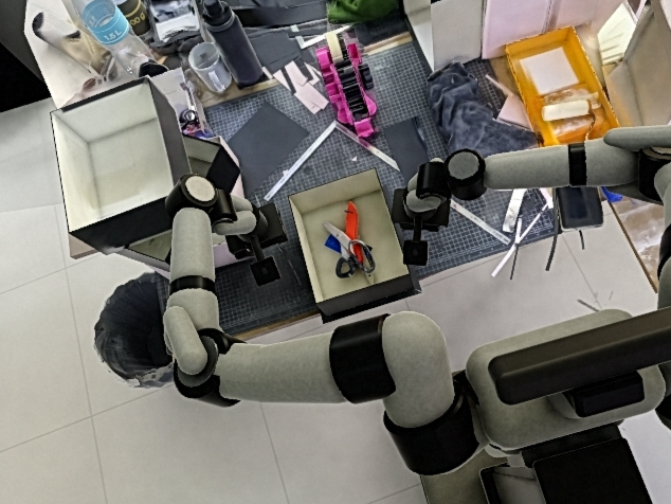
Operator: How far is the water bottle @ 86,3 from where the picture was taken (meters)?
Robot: Approximately 1.32 m
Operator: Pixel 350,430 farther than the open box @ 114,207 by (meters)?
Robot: Approximately 0.74 m
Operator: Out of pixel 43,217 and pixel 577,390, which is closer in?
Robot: Pixel 577,390
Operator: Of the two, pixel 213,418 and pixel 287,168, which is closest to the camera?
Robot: Pixel 287,168
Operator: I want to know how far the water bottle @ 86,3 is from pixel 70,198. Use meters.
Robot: Approximately 0.52 m
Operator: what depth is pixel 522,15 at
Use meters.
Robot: Approximately 1.27 m
